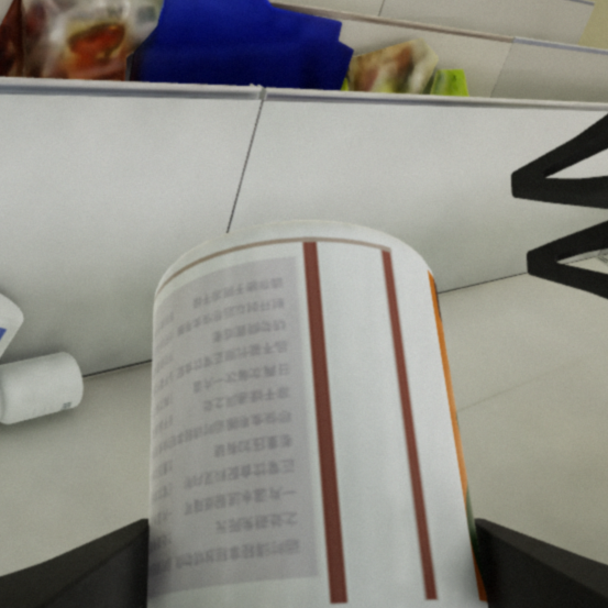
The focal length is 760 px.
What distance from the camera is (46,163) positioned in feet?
1.842

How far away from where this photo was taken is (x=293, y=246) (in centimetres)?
10.6

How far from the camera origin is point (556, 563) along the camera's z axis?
8.4 cm

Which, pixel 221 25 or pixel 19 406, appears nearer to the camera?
pixel 19 406

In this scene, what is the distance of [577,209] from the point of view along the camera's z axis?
122.5 centimetres

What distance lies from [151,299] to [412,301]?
24.58 inches

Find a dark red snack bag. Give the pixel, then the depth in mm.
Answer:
(9, 53), 819 mm

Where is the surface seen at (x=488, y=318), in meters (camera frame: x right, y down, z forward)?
(0.257, 0.020, 1.060)

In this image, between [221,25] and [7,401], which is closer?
[7,401]

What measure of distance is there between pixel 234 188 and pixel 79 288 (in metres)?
0.168

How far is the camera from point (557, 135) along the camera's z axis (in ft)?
3.431

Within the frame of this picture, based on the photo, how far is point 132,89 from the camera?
1.899 feet

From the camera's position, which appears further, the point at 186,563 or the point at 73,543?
the point at 73,543

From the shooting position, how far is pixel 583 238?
1.369 ft

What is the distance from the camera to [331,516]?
0.297 ft

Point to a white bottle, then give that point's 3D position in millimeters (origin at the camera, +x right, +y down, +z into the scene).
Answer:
(53, 394), at (-210, 75, 632)

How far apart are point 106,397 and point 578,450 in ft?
1.691

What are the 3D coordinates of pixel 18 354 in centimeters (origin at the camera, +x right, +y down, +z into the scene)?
(-24.5, 4.3, 64.7)

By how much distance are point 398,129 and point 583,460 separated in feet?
1.350
